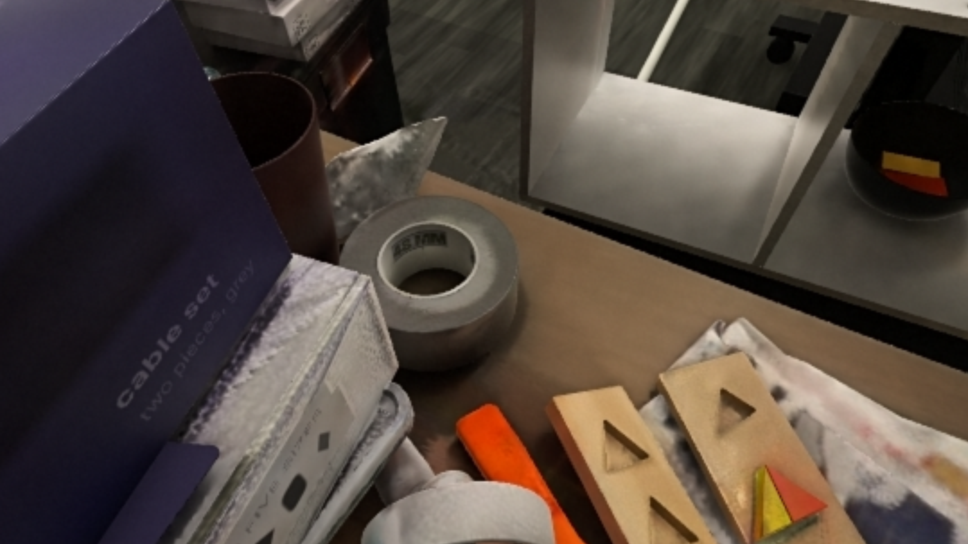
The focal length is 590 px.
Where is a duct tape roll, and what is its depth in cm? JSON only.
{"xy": [457, 331], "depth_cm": 34.4}
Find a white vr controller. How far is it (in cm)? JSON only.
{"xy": [428, 543], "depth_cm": 23.4}
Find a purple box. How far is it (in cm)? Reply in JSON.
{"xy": [24, 254], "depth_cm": 13.9}
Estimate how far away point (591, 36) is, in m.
0.78
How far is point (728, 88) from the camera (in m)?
1.74
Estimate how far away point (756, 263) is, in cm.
68.9
